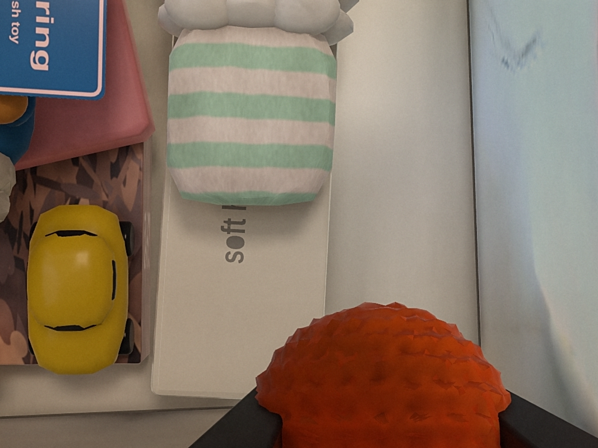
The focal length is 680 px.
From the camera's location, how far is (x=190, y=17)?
0.18m

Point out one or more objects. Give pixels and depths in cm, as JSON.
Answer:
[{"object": "yellow toy", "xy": [73, 287], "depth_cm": 20.3}]

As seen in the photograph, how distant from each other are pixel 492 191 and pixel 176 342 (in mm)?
121

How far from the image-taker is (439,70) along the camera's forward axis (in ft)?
0.85

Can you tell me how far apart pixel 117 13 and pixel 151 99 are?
0.04 metres

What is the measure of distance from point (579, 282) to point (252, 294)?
0.10m

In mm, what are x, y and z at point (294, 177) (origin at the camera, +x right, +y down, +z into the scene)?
(-1, -13, 185)

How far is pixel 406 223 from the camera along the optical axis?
10.13 inches

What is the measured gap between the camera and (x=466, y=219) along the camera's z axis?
0.849 ft

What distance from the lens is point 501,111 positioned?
0.23 m

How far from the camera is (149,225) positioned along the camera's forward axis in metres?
0.25

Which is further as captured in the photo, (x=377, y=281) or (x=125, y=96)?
(x=377, y=281)

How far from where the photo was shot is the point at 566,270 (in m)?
0.18

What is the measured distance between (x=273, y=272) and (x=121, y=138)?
6.5 centimetres

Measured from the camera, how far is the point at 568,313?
182 mm

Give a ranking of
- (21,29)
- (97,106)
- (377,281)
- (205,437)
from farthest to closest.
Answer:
(377,281) > (97,106) > (21,29) > (205,437)

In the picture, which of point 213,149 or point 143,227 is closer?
point 213,149

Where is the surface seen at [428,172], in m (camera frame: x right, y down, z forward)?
(0.049, -0.020, 0.259)
